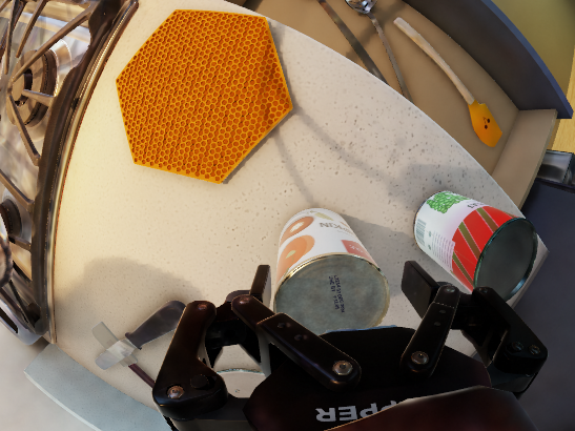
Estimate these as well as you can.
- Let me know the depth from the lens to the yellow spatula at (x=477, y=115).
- approximately 38.0 cm
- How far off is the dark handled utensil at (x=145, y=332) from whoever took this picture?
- approximately 27.2 cm
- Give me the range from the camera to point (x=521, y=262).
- approximately 14.6 cm
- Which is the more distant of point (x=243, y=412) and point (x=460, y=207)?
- point (x=460, y=207)
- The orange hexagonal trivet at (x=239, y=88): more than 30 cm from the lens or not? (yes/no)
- no
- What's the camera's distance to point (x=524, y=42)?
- approximately 22.3 cm
